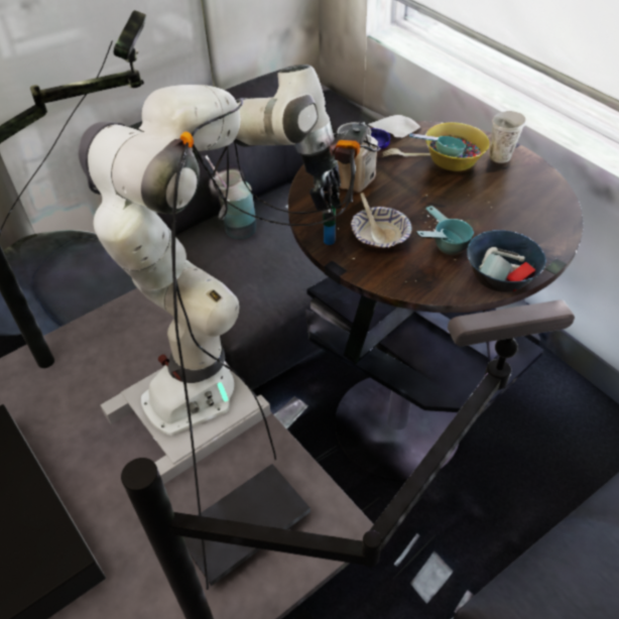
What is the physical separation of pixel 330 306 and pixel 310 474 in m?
0.693

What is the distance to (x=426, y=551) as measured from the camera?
2.206 meters

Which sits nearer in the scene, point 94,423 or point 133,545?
point 133,545

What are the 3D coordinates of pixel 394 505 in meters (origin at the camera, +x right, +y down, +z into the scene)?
(0.109, 0.252, 0.846)

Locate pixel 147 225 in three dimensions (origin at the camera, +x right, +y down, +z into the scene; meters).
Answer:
(-0.270, -0.140, 1.102)

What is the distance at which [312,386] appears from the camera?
267.9 cm

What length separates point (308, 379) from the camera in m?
2.703

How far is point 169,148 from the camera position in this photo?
1029mm

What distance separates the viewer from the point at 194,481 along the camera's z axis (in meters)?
1.487

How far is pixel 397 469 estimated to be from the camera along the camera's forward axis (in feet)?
7.881

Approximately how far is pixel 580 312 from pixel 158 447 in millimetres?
1746

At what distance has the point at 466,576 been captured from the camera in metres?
2.149

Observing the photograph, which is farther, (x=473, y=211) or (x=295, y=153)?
(x=295, y=153)

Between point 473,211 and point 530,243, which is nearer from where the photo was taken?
point 530,243

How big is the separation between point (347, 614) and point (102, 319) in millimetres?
1193

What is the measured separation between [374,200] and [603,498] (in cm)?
109.9

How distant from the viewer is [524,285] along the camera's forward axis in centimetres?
151.1

